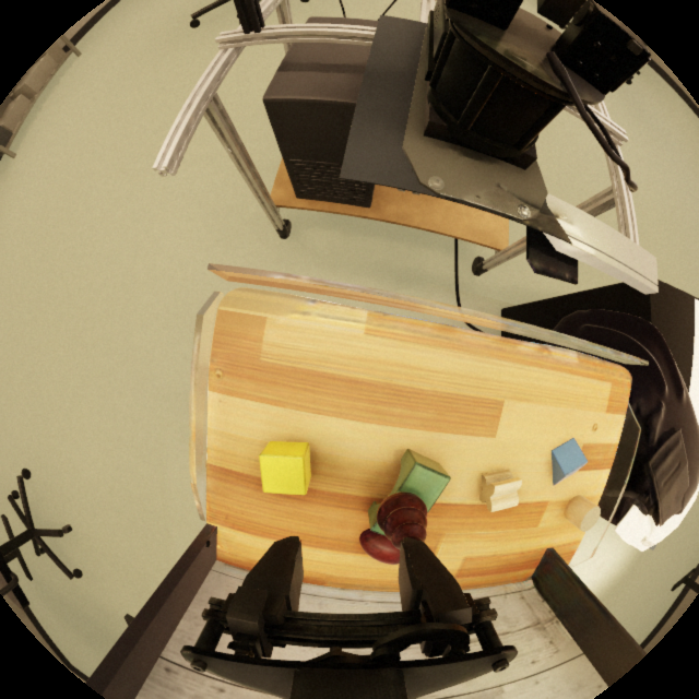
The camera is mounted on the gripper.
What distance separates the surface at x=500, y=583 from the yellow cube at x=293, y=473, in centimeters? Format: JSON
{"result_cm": 25.6}
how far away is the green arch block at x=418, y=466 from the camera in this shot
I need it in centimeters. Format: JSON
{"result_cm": 17.4}
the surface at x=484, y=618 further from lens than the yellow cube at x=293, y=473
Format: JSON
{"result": false}
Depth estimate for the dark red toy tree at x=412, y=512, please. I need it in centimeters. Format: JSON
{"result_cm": 15.2}
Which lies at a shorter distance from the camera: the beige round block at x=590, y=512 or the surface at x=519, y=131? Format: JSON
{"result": "surface at x=519, y=131"}
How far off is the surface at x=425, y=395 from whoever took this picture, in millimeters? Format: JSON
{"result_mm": 203}
